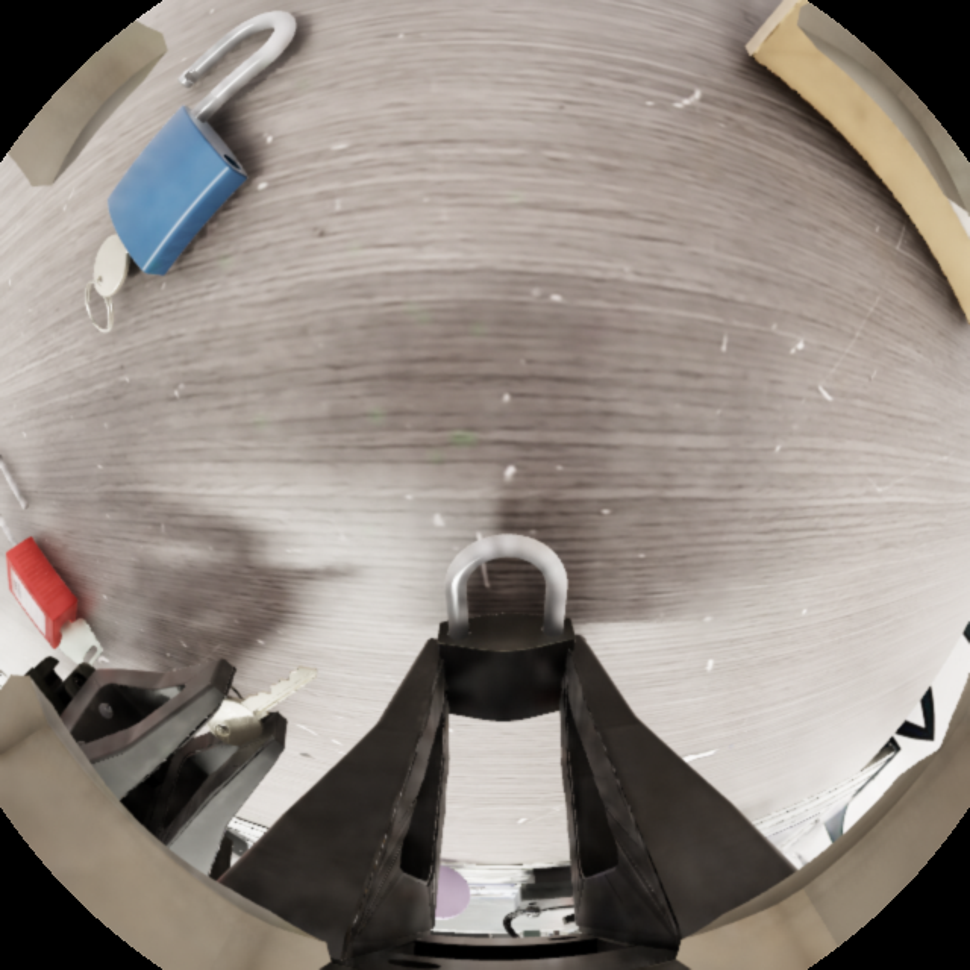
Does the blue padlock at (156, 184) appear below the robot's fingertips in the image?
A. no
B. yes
A. no

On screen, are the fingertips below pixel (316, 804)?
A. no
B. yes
A. no

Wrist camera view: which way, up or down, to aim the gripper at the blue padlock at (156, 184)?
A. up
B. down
A. up

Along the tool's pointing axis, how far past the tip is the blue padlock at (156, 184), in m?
0.020 metres

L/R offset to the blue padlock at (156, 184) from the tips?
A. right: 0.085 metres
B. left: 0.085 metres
B. left: 0.085 metres

